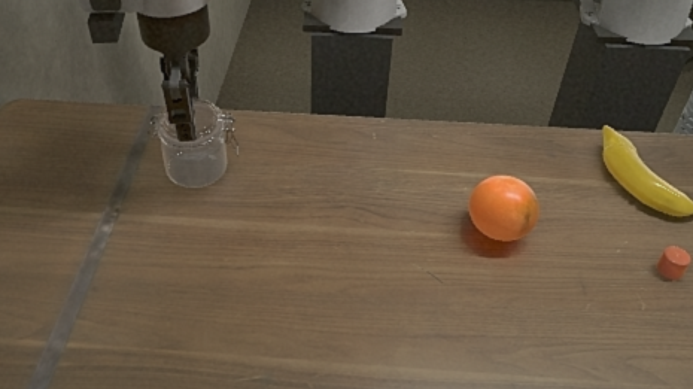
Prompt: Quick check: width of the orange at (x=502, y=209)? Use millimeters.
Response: 76 mm

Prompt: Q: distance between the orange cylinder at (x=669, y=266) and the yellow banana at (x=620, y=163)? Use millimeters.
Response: 153 mm

